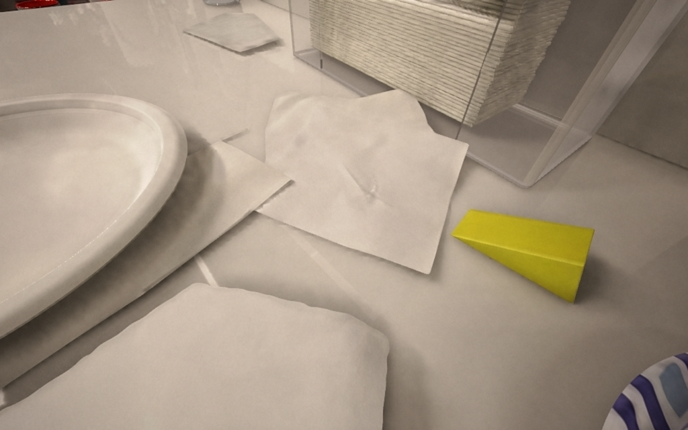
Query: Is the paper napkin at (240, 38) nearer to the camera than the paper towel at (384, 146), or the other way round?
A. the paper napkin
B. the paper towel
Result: B.
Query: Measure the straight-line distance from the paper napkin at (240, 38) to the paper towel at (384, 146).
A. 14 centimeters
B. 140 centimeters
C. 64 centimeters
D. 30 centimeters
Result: D.
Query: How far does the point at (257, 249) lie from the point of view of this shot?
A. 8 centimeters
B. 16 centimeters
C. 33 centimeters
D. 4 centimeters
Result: B.
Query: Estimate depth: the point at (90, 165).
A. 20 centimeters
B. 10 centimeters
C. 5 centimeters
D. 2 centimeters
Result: A.
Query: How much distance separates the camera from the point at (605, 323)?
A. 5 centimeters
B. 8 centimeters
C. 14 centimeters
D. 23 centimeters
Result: C.
